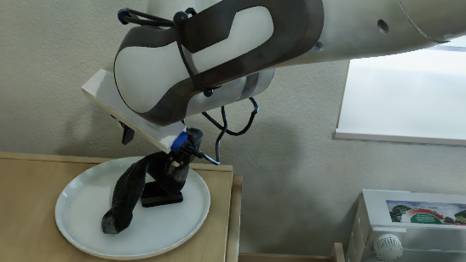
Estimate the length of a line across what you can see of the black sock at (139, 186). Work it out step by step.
Real size ≈ 8.4 cm
Edges: (130, 166), (150, 207)
Size in the image = √((150 − 130)² + (207 − 166)²) = 46 px
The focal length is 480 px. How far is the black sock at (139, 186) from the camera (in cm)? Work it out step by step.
Depth = focal length × real size ÷ size in the image = 480 × 8.4 ÷ 46 = 87.7 cm
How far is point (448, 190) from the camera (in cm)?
115.8
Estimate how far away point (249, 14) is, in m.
0.364
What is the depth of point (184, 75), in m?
0.425
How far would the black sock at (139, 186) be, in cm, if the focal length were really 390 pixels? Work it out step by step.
Depth = focal length × real size ÷ size in the image = 390 × 8.4 ÷ 46 = 71.2 cm
